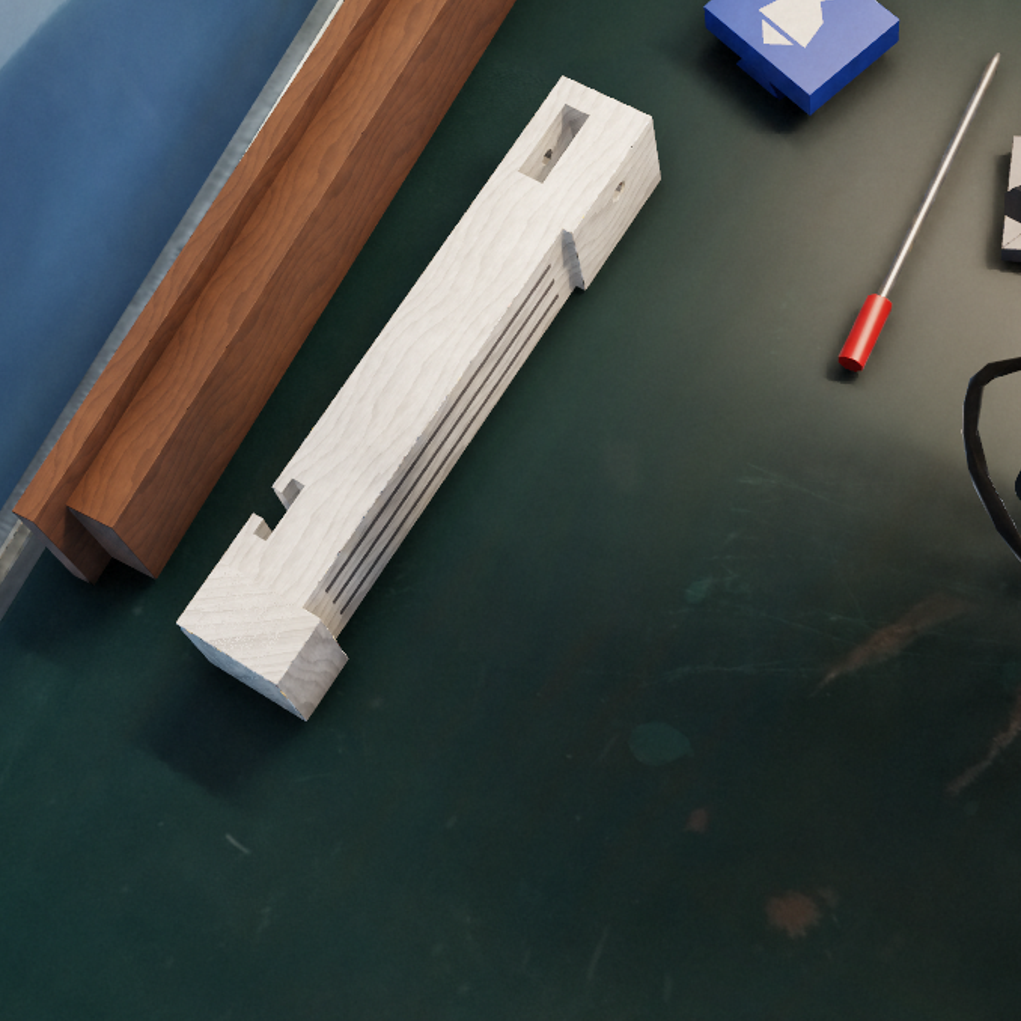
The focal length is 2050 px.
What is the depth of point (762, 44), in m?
0.747
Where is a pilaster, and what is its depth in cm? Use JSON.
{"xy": [503, 253], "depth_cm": 70.5}
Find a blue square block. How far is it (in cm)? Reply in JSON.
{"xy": [841, 30], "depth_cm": 74.4}
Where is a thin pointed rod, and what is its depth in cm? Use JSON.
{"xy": [880, 304], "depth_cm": 71.1}
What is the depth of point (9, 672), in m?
0.717
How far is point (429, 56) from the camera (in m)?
0.749
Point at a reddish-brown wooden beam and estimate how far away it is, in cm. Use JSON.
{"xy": [193, 423], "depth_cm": 69.9}
